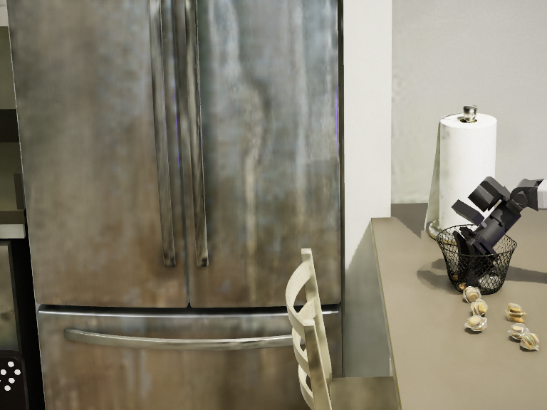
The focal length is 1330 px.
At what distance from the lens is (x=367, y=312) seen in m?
3.664

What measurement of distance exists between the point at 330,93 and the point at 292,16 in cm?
22.2

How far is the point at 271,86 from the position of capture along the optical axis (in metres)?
3.383

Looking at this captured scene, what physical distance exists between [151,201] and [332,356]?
2.163 feet

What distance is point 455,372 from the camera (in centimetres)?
271.6

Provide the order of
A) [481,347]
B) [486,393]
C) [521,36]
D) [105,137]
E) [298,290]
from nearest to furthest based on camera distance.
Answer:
1. [486,393]
2. [481,347]
3. [298,290]
4. [105,137]
5. [521,36]

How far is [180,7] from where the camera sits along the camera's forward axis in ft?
10.879

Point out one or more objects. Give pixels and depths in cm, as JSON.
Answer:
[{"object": "black mesh basket", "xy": [482, 292], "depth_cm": 307.6}, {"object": "pale wooden chair", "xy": [313, 362], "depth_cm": 288.8}]

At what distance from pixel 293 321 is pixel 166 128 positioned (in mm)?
724

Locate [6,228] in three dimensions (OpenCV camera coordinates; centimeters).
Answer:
(-73.9, 6.6, 368.3)

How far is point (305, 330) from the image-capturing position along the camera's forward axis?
2.852 m

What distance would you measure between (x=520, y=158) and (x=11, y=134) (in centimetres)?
161.2

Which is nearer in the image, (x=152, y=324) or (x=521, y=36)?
(x=152, y=324)

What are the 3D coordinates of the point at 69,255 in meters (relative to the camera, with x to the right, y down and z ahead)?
(-0.547, 0.136, 3.572)

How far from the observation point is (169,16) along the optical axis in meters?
3.326

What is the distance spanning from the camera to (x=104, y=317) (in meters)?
3.621

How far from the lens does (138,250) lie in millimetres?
3544

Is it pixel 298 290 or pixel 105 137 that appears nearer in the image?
pixel 298 290
